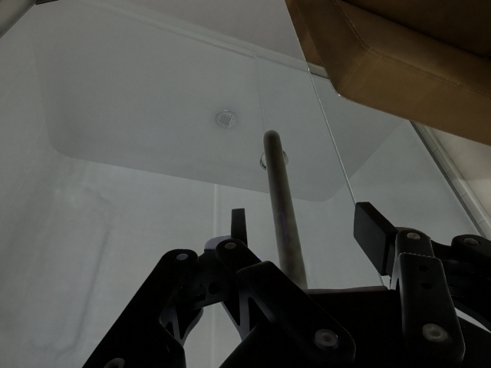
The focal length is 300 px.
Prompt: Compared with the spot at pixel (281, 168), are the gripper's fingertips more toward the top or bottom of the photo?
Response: Bottom

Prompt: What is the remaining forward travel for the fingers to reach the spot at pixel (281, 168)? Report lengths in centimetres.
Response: 11.8 centimetres

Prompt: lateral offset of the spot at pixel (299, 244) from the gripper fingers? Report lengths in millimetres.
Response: Right 14 millimetres

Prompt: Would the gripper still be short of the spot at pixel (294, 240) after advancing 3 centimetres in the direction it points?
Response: Yes

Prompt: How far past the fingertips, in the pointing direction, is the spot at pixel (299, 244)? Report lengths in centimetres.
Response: 5.3 centimetres

